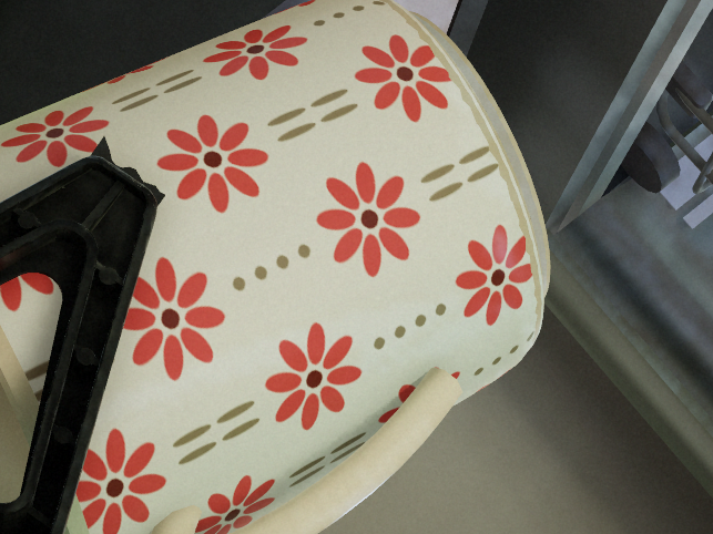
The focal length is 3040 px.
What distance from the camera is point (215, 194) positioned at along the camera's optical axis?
48.3 cm

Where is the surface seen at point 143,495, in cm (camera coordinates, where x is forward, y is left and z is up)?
(48.0, 3.4, -3.6)

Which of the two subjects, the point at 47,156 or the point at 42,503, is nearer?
the point at 42,503

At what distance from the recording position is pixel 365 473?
1.602 feet

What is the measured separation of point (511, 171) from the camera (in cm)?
49.9

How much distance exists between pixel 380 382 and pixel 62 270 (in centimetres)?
5.8

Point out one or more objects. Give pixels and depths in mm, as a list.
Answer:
- dish rack [686, 89]: 1319 mm

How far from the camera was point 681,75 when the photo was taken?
1320mm

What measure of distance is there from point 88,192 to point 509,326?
3.02 inches

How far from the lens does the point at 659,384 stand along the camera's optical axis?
4.678ft

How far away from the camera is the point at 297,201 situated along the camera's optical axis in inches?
19.09

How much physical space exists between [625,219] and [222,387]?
38.15 inches

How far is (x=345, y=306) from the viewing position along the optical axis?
48.7cm

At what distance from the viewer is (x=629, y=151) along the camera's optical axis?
1.424 m

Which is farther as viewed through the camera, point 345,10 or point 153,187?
point 345,10

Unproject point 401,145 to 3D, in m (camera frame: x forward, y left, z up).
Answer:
(0.491, -0.007, 0.020)

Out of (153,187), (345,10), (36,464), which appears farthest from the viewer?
(345,10)
